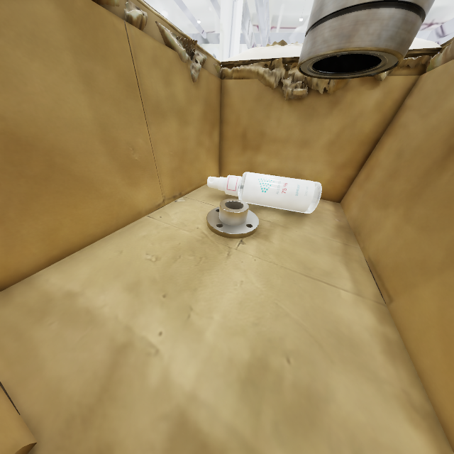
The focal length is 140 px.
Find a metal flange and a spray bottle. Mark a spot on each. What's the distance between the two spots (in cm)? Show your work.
Metal flange: pixel (235, 225), depth ≈ 14.3 cm
Spray bottle: pixel (297, 189), depth ≈ 16.5 cm
Gap in the image plane ≈ 8.5 cm
Depth gap = 16.5 - 14.3 = 2.2 cm
Straight-line distance = sqrt(gap in the image plane^2 + depth gap^2) = sqrt(8.5^2 + 2.2^2) = 8.8 cm
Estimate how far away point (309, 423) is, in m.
0.053
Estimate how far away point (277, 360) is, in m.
0.067
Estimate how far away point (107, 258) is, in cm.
10.7
